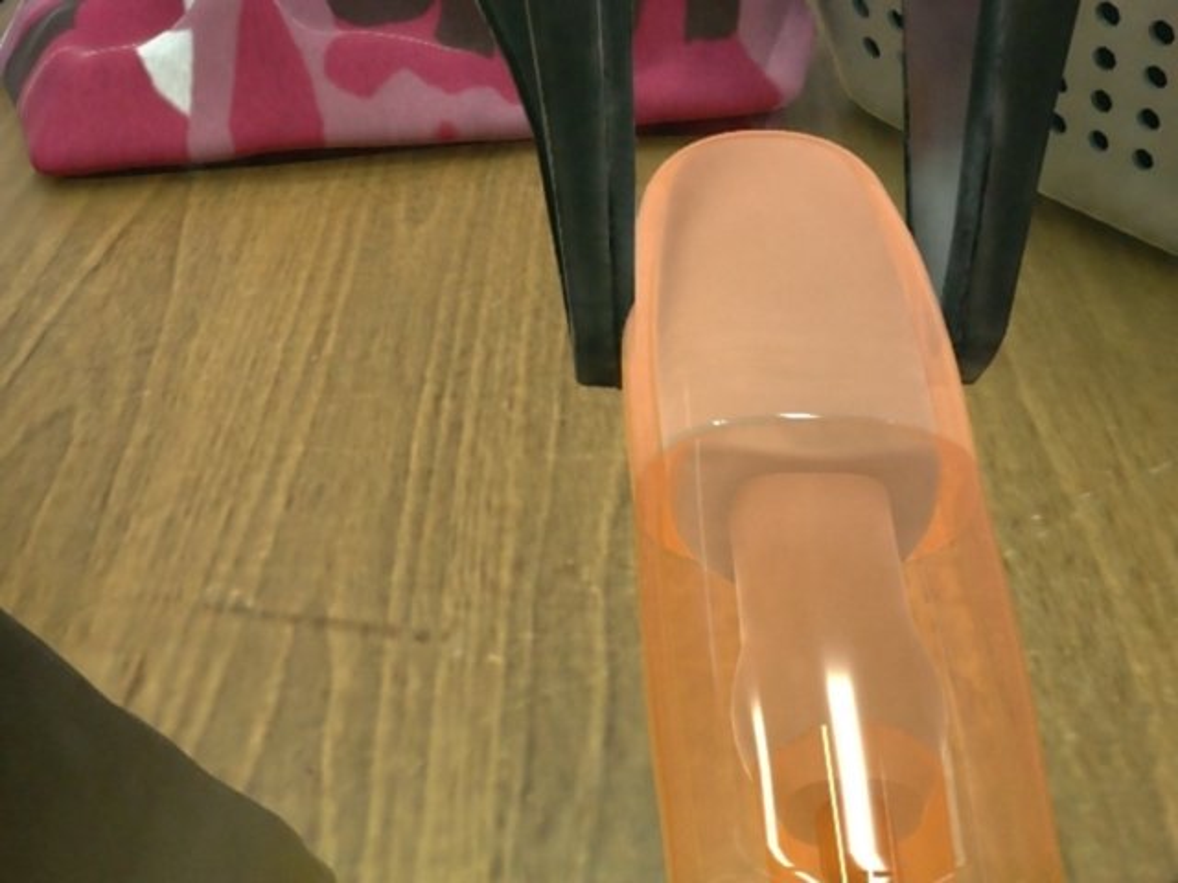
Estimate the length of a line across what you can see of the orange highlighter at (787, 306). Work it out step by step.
Actual span ≈ 2.5 cm
Opposite edges: (626, 325), (932, 289)
Span in the image = sqrt((932 - 626)^2 + (325 - 289)^2) = 308 px
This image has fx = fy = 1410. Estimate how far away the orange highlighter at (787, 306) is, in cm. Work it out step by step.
Depth = focal length * actual span / span in the image = 1410 * 2.5 / 308 = 11.4 cm
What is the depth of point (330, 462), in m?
0.30
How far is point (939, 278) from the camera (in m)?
0.12
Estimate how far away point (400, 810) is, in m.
0.23
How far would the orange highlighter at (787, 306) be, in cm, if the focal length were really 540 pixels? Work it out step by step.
Depth = focal length * actual span / span in the image = 540 * 2.5 / 308 = 4.4 cm
